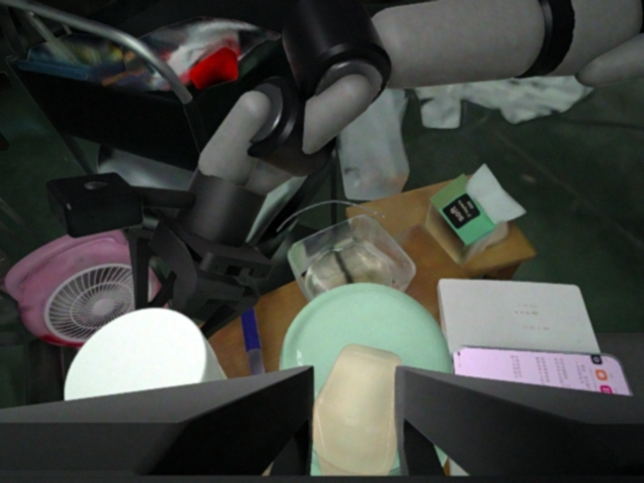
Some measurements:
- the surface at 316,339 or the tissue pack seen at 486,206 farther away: The tissue pack seen at 486,206
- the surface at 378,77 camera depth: 266 mm
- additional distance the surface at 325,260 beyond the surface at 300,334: 291 mm
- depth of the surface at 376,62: 260 mm
